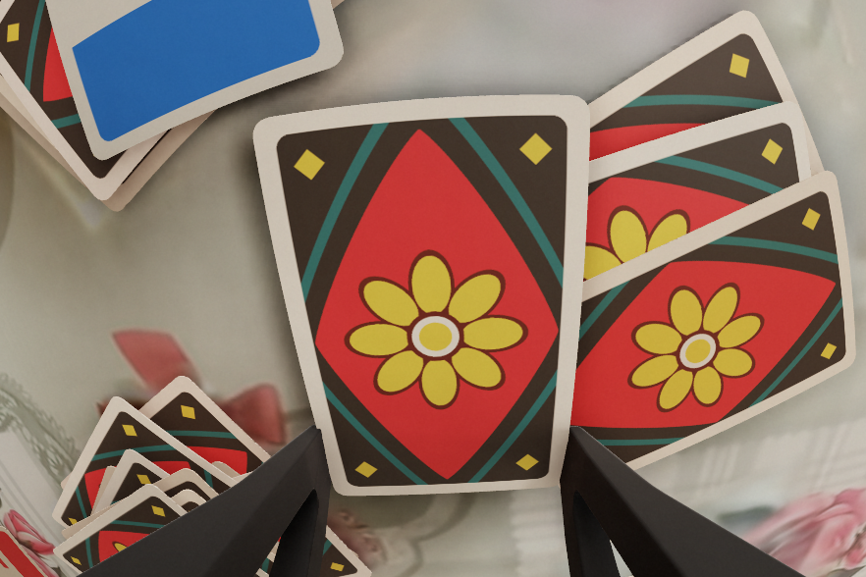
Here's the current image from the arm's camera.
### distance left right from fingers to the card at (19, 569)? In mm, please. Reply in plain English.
Roughly 209 mm to the left.

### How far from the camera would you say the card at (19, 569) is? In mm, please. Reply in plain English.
I'd say 181 mm.

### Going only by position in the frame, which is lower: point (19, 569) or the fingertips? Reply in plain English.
In the frame, point (19, 569) appears lower than the fingertips.

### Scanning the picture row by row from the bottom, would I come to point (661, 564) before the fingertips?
Yes.

